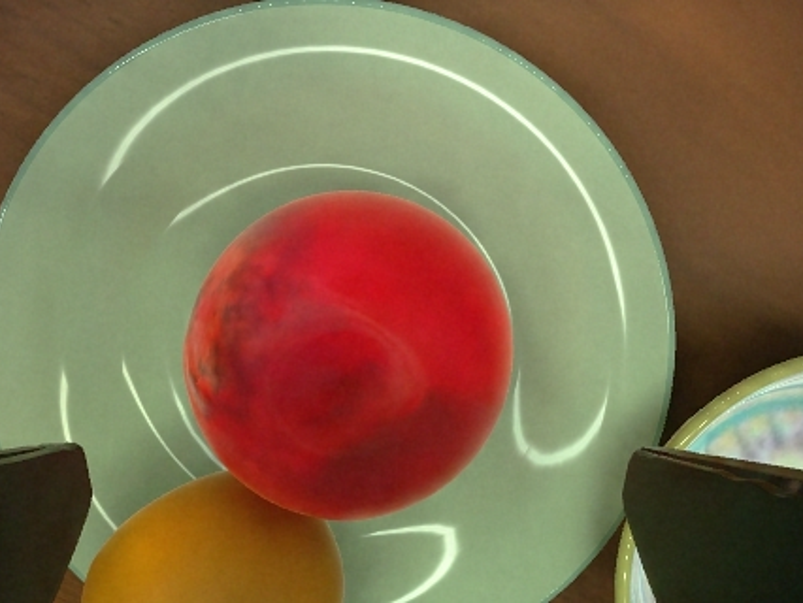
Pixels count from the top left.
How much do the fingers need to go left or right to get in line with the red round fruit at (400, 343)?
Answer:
right: 8 mm
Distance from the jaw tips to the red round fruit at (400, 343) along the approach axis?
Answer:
approx. 32 mm
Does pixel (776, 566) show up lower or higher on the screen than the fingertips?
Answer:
lower
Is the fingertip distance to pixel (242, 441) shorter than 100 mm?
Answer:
yep
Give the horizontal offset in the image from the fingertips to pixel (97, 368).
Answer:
left: 74 mm
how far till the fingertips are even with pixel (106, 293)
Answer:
approx. 89 mm
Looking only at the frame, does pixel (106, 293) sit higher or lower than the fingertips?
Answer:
higher
